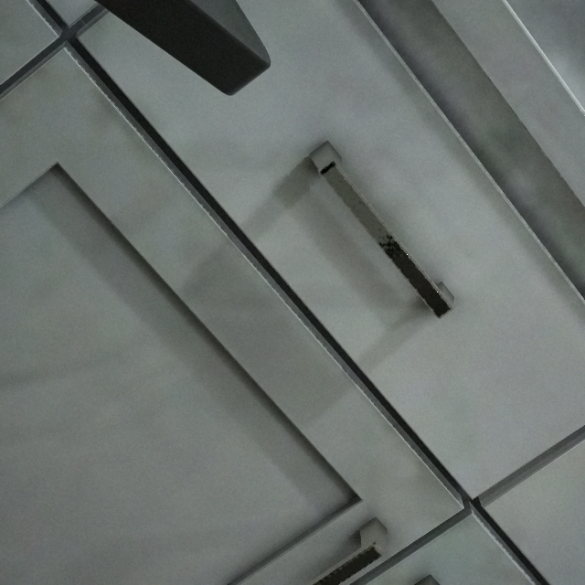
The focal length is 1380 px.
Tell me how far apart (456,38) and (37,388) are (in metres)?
0.390

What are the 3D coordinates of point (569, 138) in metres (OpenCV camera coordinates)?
(0.186, -0.103, 0.923)

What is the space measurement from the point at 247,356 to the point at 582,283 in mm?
250

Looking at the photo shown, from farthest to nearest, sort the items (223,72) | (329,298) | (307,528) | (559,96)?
(307,528)
(329,298)
(559,96)
(223,72)

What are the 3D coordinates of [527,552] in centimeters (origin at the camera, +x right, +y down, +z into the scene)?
(18.3, 20.3, 107.4)

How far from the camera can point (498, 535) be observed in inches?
42.91

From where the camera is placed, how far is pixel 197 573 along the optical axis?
3.533 feet

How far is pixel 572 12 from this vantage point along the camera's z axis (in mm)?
1534

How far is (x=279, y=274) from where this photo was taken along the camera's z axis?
0.968 metres

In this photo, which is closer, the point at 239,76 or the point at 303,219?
the point at 239,76

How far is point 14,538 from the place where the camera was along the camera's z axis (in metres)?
1.057

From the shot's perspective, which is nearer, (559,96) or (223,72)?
(223,72)

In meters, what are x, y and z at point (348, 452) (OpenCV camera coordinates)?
(0.042, 0.119, 1.029)

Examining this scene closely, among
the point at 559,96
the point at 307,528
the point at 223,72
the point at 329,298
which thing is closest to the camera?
the point at 223,72

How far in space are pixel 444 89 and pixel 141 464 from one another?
0.358 meters

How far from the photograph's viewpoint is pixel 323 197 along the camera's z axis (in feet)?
3.103

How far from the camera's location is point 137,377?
3.299 feet

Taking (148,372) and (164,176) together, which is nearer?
(164,176)

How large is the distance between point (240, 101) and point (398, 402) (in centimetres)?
25.5

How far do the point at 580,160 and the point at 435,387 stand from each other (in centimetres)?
19.9

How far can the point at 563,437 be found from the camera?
1030mm

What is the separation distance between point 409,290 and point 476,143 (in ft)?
0.372

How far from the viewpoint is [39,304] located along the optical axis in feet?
3.213
